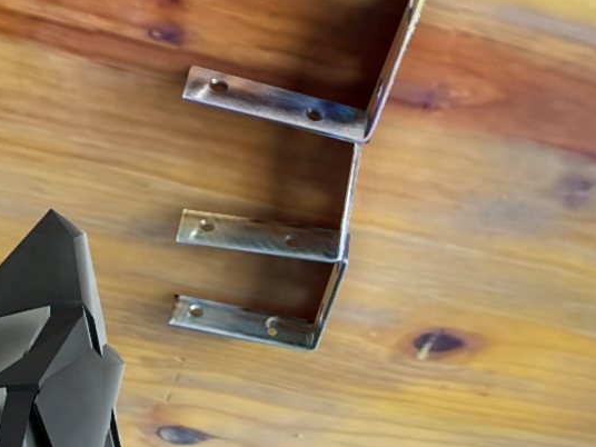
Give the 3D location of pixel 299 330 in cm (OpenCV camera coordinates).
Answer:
(0.1, 4.5, 42.7)

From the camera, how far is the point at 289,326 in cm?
42.7

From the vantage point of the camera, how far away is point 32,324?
0.303ft

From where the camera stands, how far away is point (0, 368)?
88mm

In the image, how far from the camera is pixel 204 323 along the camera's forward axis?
0.421 m

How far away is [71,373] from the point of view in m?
0.091

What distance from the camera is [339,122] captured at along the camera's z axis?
13.13 inches

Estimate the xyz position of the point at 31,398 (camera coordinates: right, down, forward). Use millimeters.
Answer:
(-22, 14, 86)

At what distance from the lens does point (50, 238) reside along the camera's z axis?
10.3cm

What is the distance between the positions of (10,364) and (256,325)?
33.7 cm

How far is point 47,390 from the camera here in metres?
0.087

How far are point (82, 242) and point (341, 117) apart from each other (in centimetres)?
23.6
